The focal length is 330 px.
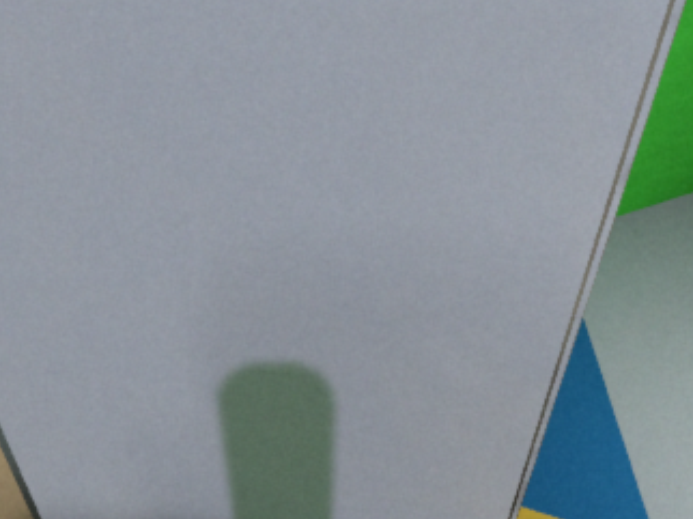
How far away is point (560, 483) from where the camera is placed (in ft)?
5.01

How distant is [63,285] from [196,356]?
0.01 m

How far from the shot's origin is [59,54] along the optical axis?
0.074 feet

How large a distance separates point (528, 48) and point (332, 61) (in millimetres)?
14

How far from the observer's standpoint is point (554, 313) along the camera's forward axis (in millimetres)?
34

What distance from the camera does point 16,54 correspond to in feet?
0.07

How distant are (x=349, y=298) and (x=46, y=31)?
0.03m

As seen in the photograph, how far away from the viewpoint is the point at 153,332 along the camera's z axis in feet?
0.10

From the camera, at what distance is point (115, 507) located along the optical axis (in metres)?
0.03

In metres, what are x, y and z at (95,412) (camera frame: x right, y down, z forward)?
(-0.026, 0.016, 0.030)

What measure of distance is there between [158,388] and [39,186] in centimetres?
2.1

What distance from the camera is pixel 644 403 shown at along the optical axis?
151.6cm

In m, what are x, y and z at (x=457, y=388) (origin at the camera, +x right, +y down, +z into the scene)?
(0.011, 0.014, 0.036)

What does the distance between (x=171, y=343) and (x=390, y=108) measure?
2.8 centimetres

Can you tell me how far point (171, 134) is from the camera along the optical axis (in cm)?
2.5

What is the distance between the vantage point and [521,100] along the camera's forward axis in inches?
1.11

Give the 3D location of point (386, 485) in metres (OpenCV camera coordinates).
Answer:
(0.004, 0.027, 0.038)
